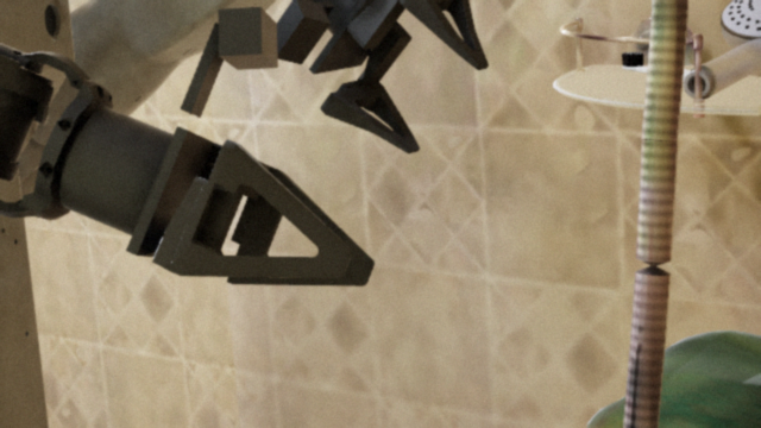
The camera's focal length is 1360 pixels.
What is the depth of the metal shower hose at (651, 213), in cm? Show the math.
True size: about 1.3 cm
Opposite edges: (638, 212), (673, 215)
Size in the image = sqrt((673 - 638)^2 + (215 - 212)^2) = 35 px
Depth = focal length * true size / size in the image = 1360 * 1.3 / 35 = 50.5 cm
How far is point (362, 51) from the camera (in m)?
1.10
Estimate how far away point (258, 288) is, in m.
1.57
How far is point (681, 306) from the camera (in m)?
1.25
